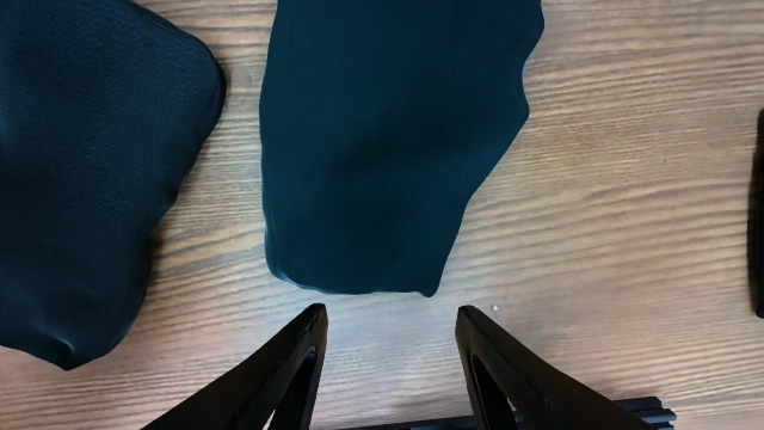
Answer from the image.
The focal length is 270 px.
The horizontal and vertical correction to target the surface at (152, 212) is 15.1 centimetres to the left and 0.6 centimetres up.
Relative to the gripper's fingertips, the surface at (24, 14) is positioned 18.2 centimetres to the left, 11.0 centimetres up and 8.3 centimetres forward.
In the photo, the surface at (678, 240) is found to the right of the gripper.
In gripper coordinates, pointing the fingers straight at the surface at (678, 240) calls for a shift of 22.9 centimetres to the right and 3.2 centimetres down.
